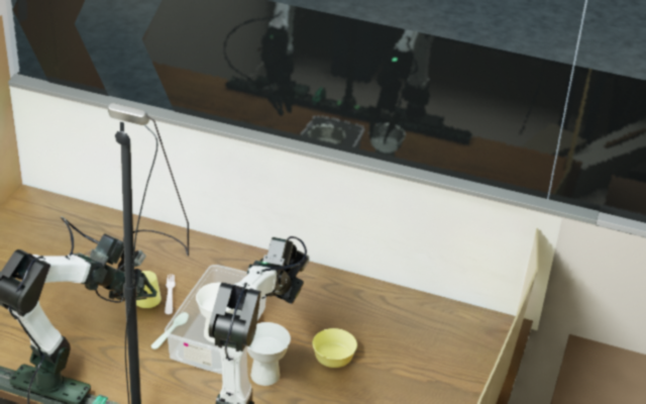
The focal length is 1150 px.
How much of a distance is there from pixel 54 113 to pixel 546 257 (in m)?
1.509

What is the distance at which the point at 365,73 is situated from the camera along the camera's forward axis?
304.5 cm

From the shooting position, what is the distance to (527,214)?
10.089ft

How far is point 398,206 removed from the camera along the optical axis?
320.6cm

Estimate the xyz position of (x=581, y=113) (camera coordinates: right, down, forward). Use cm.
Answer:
(65.1, -22.2, 289.5)

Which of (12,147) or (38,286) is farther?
(12,147)

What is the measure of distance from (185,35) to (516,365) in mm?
1276

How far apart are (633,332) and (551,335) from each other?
23.0 cm

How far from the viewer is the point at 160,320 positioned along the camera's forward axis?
3184mm

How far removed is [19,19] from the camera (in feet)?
10.969

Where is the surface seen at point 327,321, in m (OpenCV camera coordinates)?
(0.013, 0.334, 3.217)

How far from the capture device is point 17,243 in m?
3.419

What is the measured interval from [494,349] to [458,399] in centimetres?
22.4

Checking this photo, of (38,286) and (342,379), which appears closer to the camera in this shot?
(38,286)

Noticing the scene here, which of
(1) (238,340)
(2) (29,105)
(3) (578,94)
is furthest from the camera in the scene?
(2) (29,105)

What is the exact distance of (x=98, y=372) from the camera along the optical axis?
118.56 inches

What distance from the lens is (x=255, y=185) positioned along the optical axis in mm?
3339
